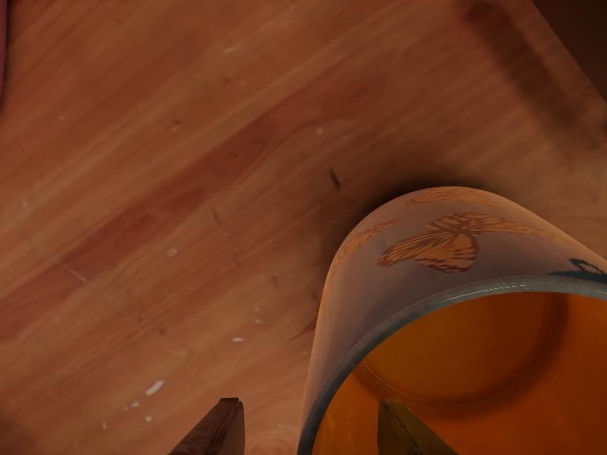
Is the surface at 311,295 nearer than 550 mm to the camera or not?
Yep
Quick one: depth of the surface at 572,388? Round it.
20 cm, roughly.
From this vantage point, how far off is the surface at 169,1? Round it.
I'd say 21 cm.
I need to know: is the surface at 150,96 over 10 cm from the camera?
Yep
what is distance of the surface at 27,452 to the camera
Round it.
Roughly 25 cm.
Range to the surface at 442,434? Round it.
The surface at 442,434 sits about 21 cm away.
